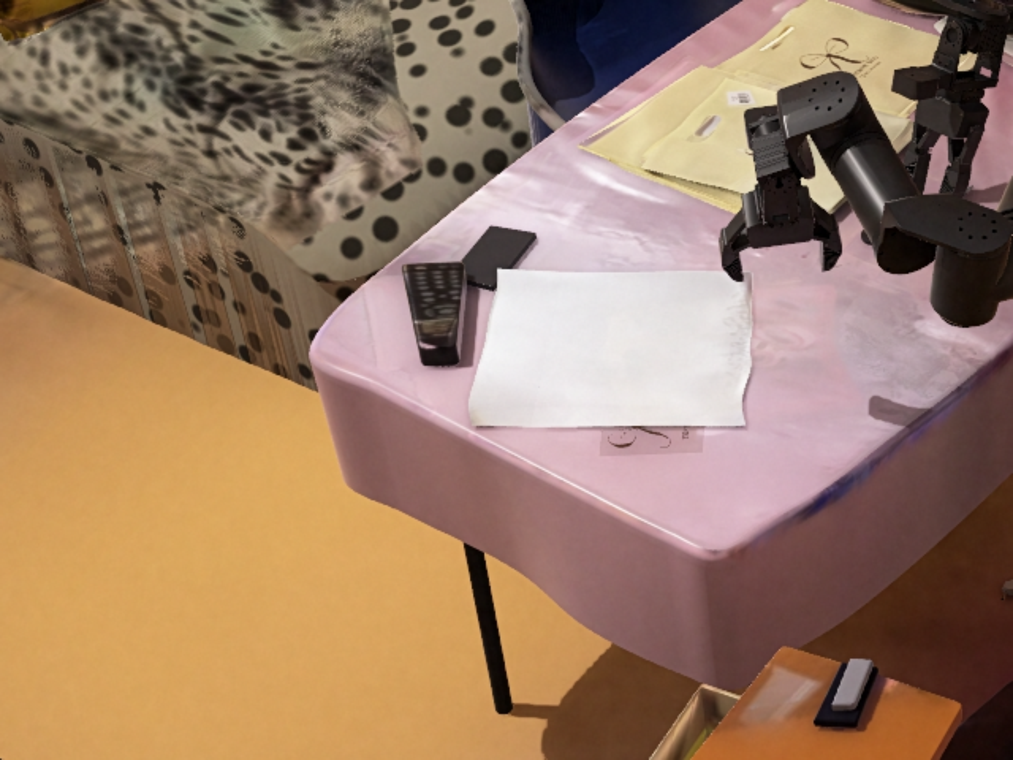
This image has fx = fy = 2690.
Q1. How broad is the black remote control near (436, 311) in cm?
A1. About 7 centimetres

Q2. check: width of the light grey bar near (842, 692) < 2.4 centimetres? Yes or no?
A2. No

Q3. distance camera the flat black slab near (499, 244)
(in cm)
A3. About 374 centimetres

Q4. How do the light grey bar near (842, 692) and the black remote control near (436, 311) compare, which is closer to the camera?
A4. The light grey bar

